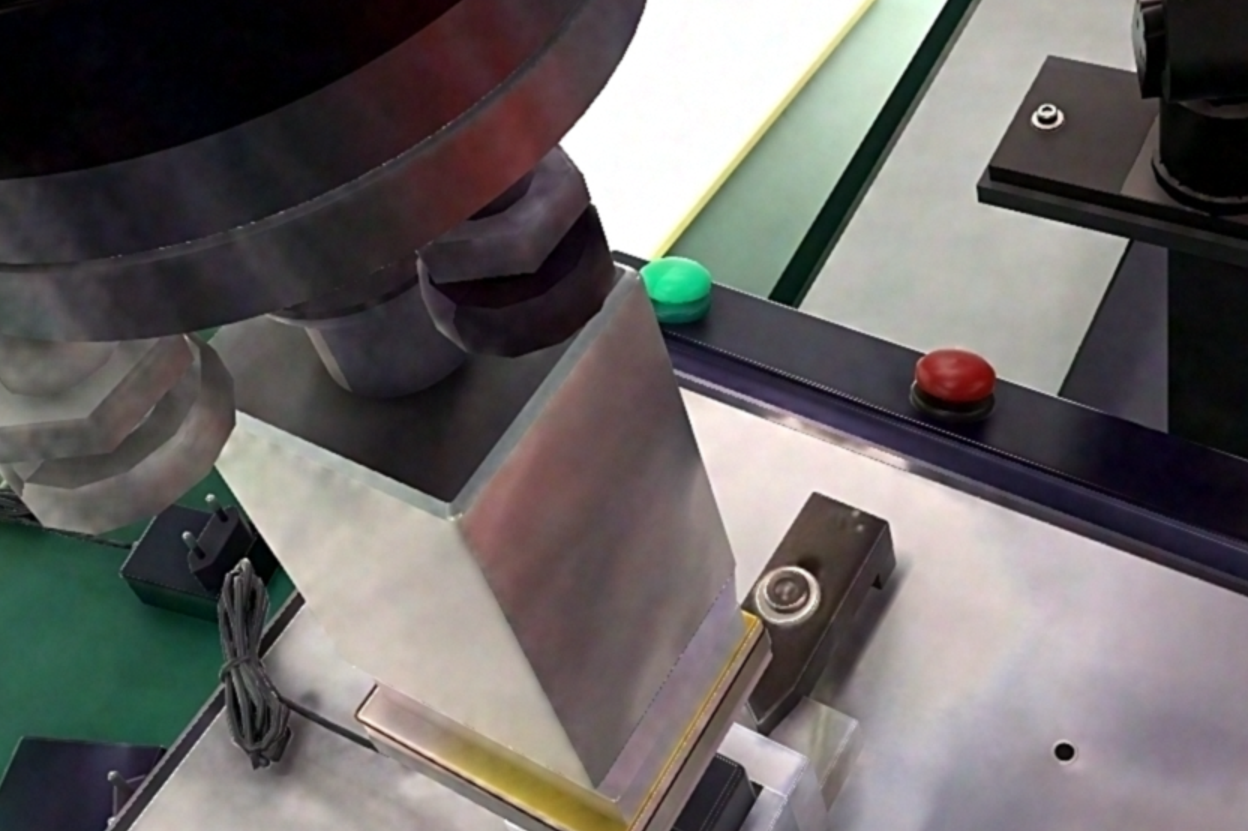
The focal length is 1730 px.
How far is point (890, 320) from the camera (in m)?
1.761
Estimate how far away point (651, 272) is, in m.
0.706
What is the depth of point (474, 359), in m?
0.336
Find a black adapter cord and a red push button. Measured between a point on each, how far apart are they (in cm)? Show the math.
Black adapter cord: pixel (258, 701), depth: about 58.3 cm
Red push button: pixel (948, 380), depth: about 64.0 cm
Gap across the image: about 26.1 cm
Depth gap = 64.0 - 58.3 = 5.7 cm
Total distance = sqrt(gap across the image^2 + depth gap^2) = sqrt(26.1^2 + 5.7^2) = 26.7 cm
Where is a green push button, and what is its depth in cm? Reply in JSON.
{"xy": [681, 276], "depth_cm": 70.3}
